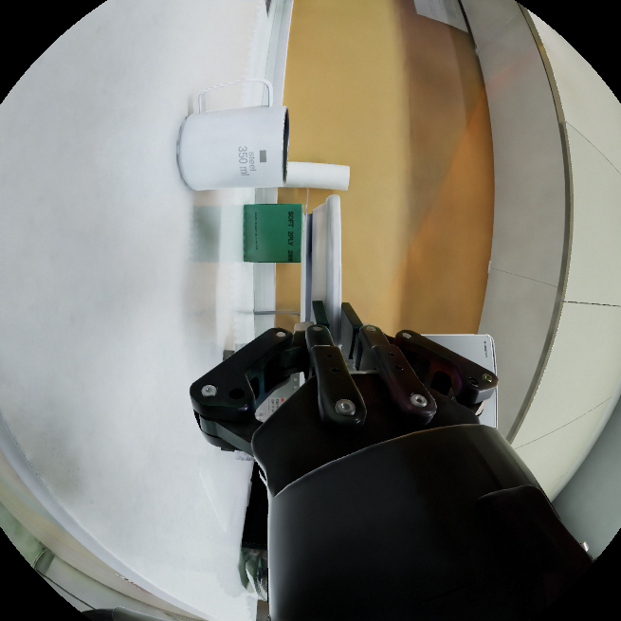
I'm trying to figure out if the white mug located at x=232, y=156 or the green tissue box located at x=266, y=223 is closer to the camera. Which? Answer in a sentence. Looking at the white mug located at x=232, y=156 and the green tissue box located at x=266, y=223, what sits nearer the lens is the white mug.
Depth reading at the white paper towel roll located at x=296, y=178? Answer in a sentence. The depth of the white paper towel roll located at x=296, y=178 is 20.1 inches.
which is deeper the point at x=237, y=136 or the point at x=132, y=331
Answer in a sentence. When the point at x=237, y=136 and the point at x=132, y=331 are compared by camera distance, the farther is the point at x=237, y=136.
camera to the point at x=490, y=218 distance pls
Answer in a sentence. The point at x=490, y=218 sits 24.4 inches from the camera.
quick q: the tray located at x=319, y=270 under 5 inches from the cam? No.
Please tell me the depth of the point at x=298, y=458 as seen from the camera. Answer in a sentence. From the viewpoint of this photo, the point at x=298, y=458 is 2.5 inches away.
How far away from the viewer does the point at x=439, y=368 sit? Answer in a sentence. Along the camera's viewing axis, the point at x=439, y=368 is 4.4 inches out.
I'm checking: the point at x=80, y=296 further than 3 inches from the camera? Yes.
